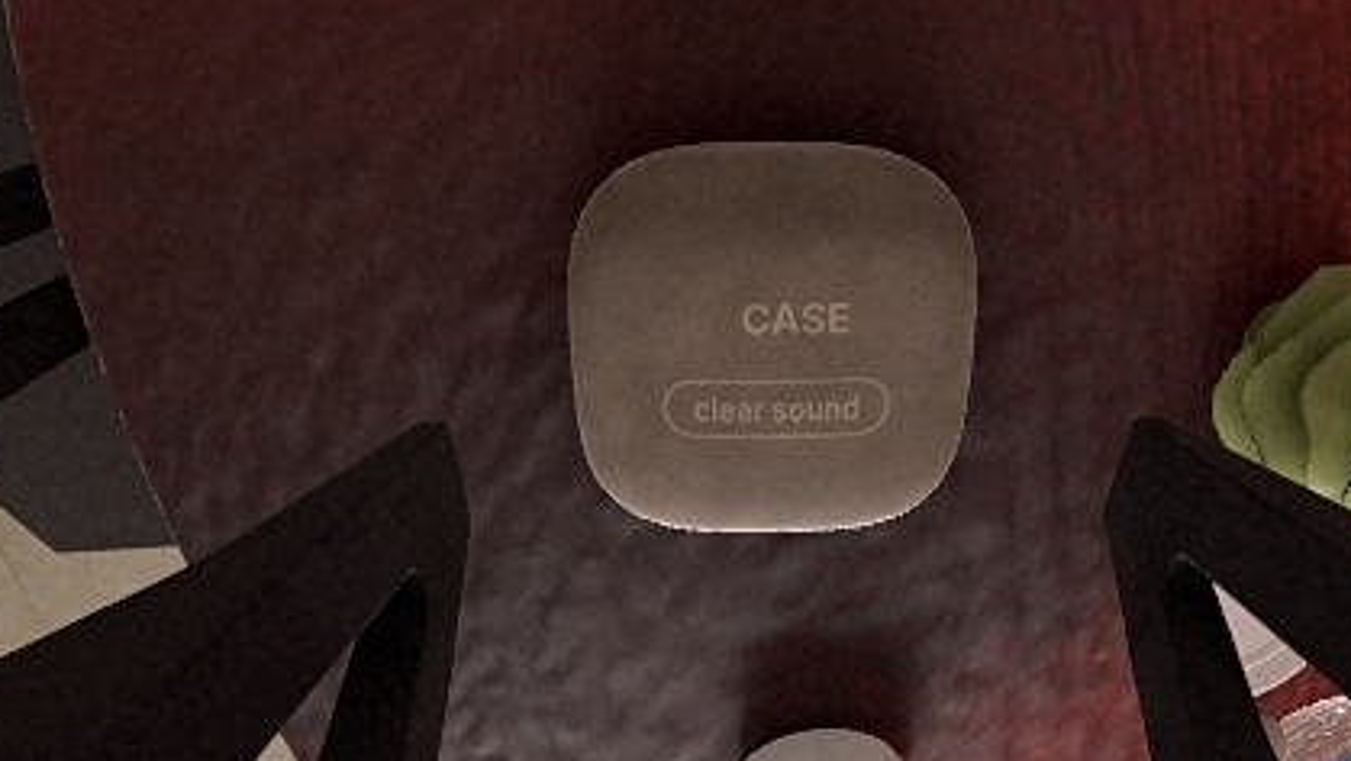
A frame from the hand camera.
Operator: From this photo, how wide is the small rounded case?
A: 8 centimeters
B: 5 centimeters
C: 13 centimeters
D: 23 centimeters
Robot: B
